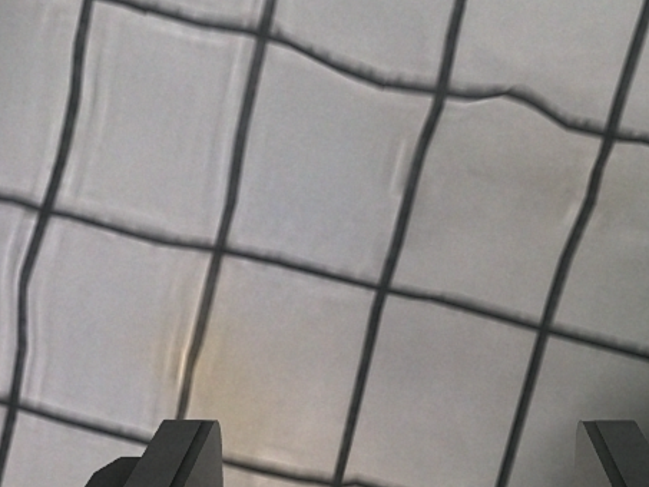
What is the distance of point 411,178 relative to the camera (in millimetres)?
258

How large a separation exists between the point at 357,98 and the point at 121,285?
2.67 inches

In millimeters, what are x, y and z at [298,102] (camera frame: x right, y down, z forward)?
(-6, -31, 256)

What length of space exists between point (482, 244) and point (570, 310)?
2.5 centimetres

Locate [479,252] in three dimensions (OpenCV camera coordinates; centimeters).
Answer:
(3.4, 0.2, 26.1)

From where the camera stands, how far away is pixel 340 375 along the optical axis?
270 millimetres

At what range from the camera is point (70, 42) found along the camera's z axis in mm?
256

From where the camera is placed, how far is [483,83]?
0.830ft

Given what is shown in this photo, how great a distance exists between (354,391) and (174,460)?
0.443 ft

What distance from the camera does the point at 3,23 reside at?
25.7cm

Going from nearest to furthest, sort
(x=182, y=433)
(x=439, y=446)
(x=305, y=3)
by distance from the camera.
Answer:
(x=182, y=433) < (x=305, y=3) < (x=439, y=446)

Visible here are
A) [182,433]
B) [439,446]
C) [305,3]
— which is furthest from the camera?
[439,446]

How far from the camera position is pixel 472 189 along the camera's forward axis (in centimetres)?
25.8

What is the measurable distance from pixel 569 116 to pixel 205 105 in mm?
79

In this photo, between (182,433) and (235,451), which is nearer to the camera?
(182,433)

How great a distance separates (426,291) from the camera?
26.4 centimetres

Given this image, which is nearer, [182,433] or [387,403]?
[182,433]

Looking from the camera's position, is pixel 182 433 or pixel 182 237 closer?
pixel 182 433

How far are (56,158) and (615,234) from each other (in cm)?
12.4

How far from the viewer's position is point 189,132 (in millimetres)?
259

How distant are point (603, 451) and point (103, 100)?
156 millimetres

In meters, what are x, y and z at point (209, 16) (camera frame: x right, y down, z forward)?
(-0.025, -0.049, 0.253)

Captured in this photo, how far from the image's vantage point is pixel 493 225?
0.260 metres
